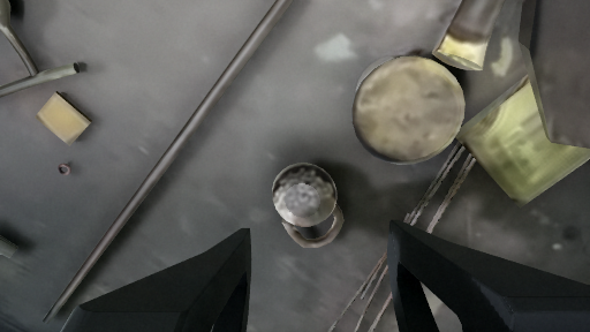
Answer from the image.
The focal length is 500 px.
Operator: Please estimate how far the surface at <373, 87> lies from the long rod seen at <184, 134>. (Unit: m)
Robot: About 0.065 metres.
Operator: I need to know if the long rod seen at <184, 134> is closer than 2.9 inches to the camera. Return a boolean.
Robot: False
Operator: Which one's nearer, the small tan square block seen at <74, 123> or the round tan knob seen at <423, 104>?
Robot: The round tan knob.
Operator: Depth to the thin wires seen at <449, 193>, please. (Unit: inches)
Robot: About 7.0 inches.
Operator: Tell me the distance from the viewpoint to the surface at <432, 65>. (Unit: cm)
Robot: About 13.8 centimetres.
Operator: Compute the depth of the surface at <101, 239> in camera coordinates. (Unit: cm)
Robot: About 18.3 centimetres.
